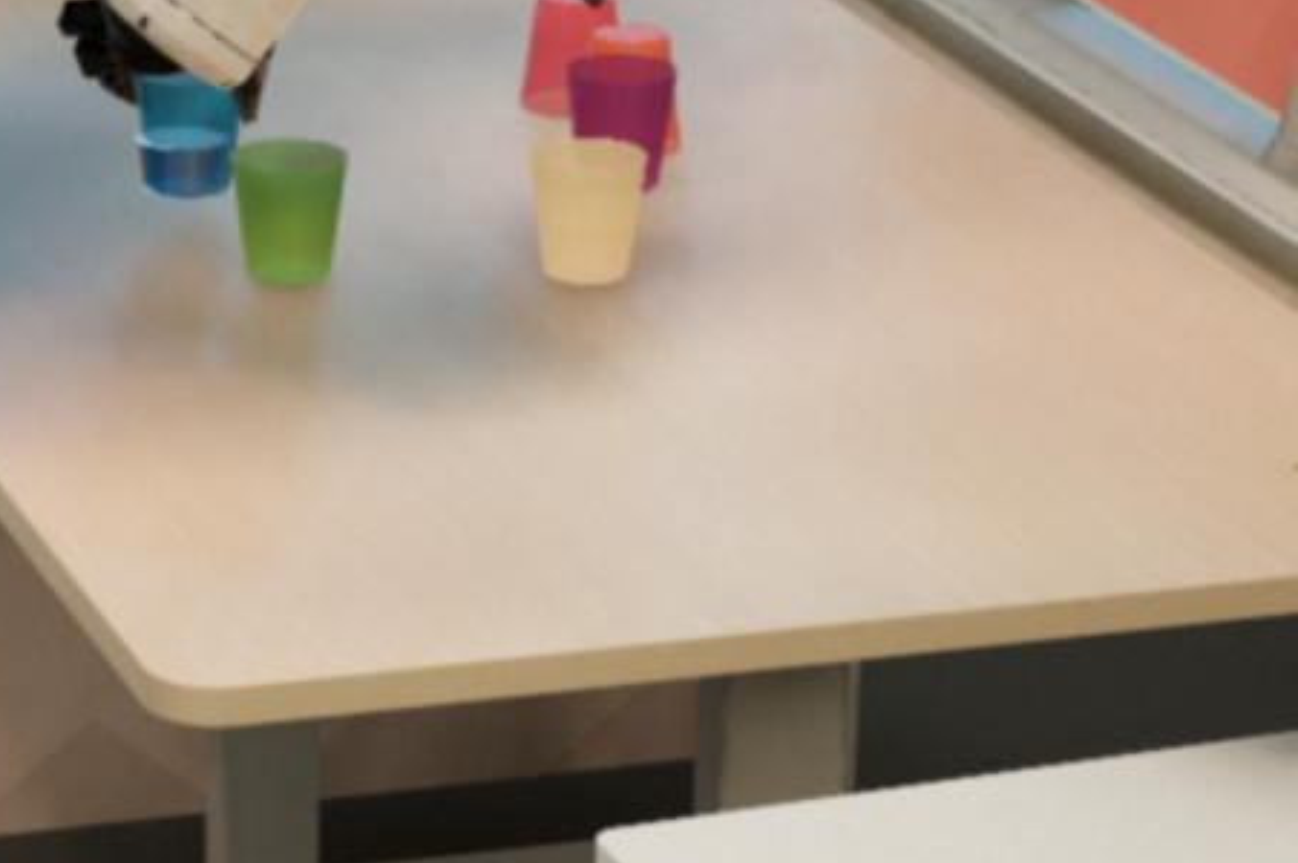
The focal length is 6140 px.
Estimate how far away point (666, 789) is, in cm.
517.2
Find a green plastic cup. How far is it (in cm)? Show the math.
Pixel: (292, 248)
Edges: (238, 212), (339, 212)
Apparent size = 339 - 238 = 101 px
Physical size ≈ 6.6 cm
Depth = focal length × physical size / apparent size = 6140 × 6.6 / 101 = 401.2 cm
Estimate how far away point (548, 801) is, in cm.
514.7
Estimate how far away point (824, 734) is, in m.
3.730
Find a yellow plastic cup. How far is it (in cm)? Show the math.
Pixel: (579, 176)
Edges: (536, 211), (638, 211)
Apparent size = 638 - 536 = 102 px
Physical size ≈ 6.7 cm
Depth = focal length × physical size / apparent size = 6140 × 6.7 / 102 = 403.3 cm
